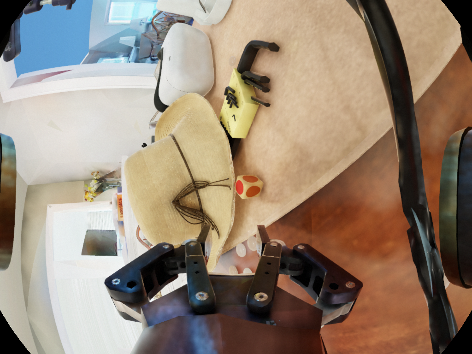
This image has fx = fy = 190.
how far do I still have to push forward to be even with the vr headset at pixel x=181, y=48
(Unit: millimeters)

111mm.

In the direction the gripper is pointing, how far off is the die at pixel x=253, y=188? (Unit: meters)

0.033m.

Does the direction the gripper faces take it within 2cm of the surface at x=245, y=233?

No.

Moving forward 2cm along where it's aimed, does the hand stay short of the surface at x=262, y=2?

Yes.

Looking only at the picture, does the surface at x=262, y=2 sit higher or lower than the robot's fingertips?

Higher.

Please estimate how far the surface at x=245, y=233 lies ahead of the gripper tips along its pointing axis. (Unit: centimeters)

7.0cm.

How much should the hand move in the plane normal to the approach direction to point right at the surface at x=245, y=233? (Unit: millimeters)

Right: 15mm / down: 33mm.

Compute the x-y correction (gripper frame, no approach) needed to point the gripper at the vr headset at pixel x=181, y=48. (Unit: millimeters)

Left: 87mm / up: 252mm.

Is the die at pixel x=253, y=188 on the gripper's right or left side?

Right.

